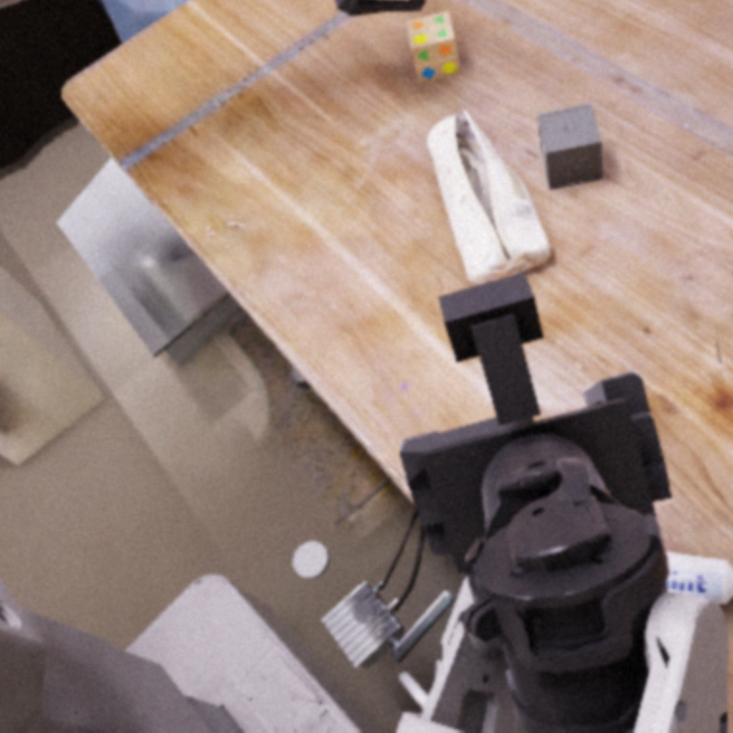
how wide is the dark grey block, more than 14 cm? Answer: No.
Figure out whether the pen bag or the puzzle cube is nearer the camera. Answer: pen bag
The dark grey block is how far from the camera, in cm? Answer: 77.5
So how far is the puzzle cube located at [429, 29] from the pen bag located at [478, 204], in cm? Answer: 26.3
